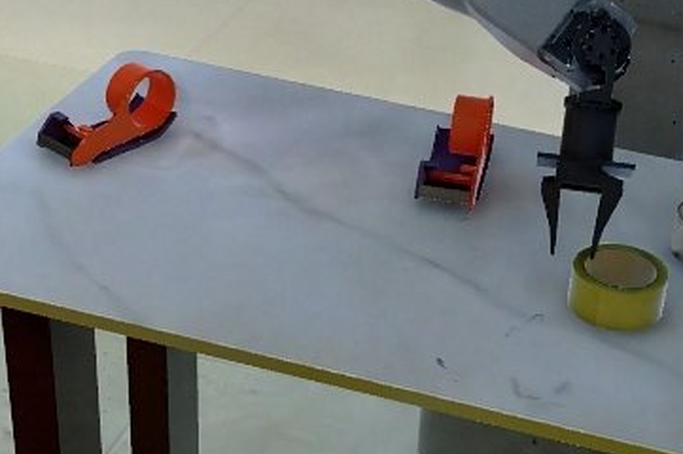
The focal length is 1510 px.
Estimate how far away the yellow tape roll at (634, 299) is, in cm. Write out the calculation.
Physical span ≈ 10.3 cm
Opposite edges: (569, 279), (665, 295)
Apparent span = √((665 − 569)² + (295 − 279)²) = 97 px
Depth = focal length × physical span / apparent span = 1510 × 10.3 / 97 = 160.3 cm
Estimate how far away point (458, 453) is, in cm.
243.6
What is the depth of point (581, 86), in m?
1.591
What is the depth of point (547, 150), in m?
1.928
